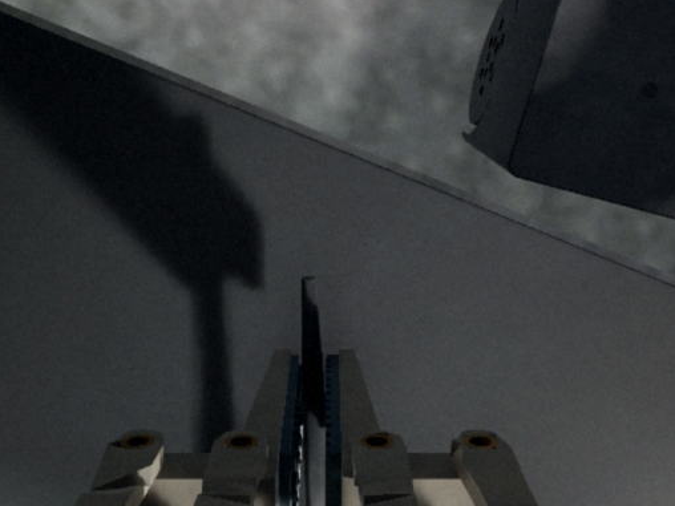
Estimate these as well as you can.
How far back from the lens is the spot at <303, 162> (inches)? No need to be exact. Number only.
9
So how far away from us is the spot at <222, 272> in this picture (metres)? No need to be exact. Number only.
0.23
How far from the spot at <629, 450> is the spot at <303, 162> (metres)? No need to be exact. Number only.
0.12
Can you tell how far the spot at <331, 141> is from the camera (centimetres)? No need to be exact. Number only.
24
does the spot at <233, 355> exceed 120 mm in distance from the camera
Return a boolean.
true
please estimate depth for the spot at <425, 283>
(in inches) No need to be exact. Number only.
9
